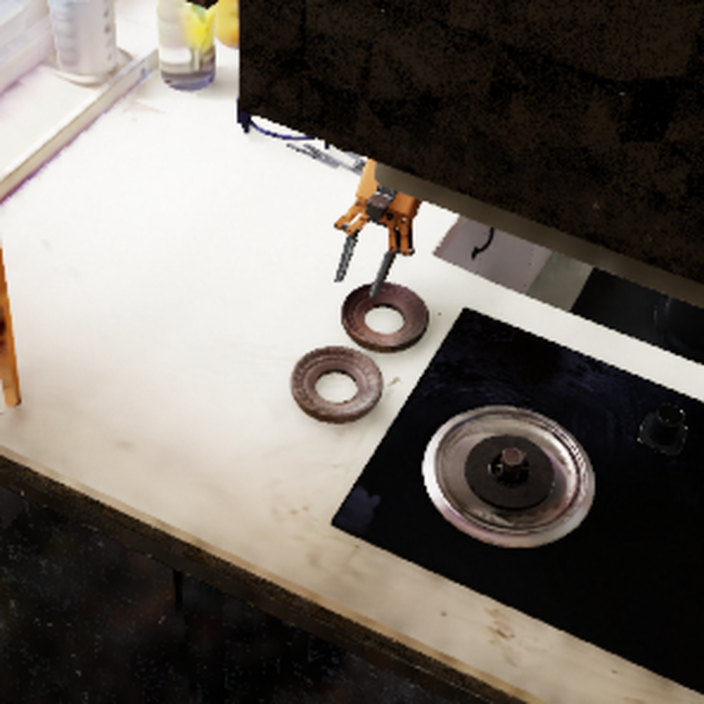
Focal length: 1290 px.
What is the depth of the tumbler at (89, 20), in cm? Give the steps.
Physical size: about 9.5 cm
Opposite edges: (52, 23), (116, 18)
Apparent size = sqrt((116 - 52)^2 + (23 - 18)^2) = 64 px
Distance from the camera = focal length * physical size / apparent size = 1290 * 9.5 / 64 = 191.5 cm
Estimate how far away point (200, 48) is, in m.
2.02
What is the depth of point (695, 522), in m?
1.58
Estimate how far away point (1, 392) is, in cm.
163.3
